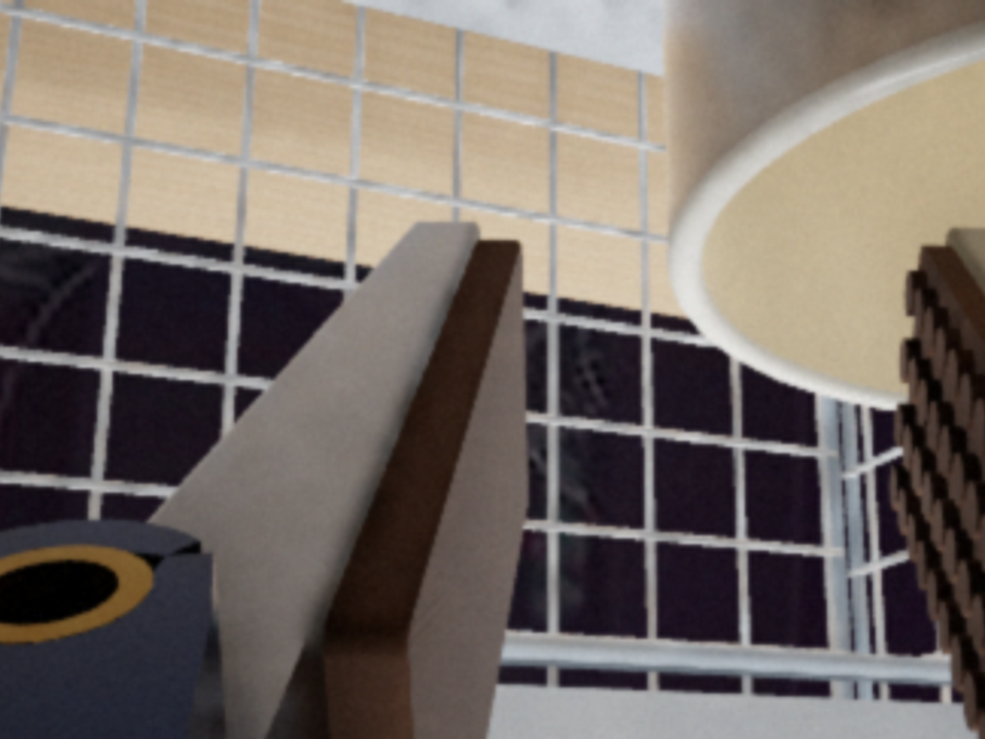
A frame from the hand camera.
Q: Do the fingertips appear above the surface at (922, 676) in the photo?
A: yes
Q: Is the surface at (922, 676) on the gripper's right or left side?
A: right
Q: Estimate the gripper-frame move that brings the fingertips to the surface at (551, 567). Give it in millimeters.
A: left by 28 millimeters / down by 123 millimeters / forward by 207 millimeters
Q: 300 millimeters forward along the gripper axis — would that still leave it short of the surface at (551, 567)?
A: no
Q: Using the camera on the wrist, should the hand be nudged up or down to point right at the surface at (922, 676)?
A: down
